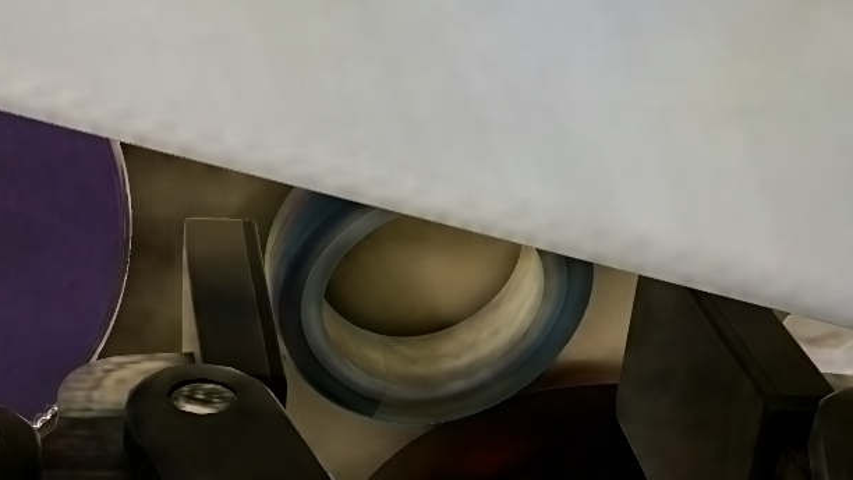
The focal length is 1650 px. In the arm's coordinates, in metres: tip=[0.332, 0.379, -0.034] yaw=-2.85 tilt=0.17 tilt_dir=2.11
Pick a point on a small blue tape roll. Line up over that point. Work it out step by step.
Small blue tape roll: pixel (303, 239)
Where the gripper would land: (400, 190)
Offset right in the image ~ -0.012 m
Offset up in the image ~ 0.001 m
Image right, in the arm's axes = (cos(yaw), sin(yaw)) = (cos(-2.85), sin(-2.85)) = (-0.958, -0.287)
Image up, in the arm's axes = (-sin(yaw), cos(yaw)) = (0.287, -0.958)
Move = offset right * image right + offset up * image up = -0.012 * (-0.958, -0.287) + 0.001 * (0.287, -0.958) = (0.012, 0.002) m
Target = tip + move = (0.332, 0.379) + (0.012, 0.002) = (0.344, 0.381) m
Distance to move = sqrt(0.012**2 + 0.002**2) = 0.012 m
Lined up already (within 0.02 m)? 0.012 < 0.02, so yes
